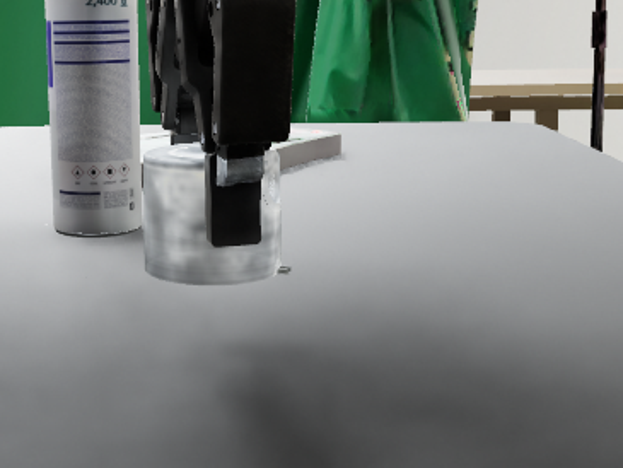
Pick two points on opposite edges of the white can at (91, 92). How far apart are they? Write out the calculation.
True size ≈ 5.9 cm
Edges: (49, 94), (139, 90)
Size in pixels = √((139 − 49)² + (94 − 90)²) = 90 px
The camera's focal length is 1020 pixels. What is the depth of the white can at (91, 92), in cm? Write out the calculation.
Depth = focal length × true size ÷ size in pixels = 1020 × 5.9 ÷ 90 = 66.9 cm
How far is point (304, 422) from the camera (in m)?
0.365
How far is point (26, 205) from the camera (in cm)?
78.0
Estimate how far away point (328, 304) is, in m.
0.507
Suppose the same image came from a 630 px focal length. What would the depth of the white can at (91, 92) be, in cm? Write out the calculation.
Depth = focal length × true size ÷ size in pixels = 630 × 5.9 ÷ 90 = 41.3 cm
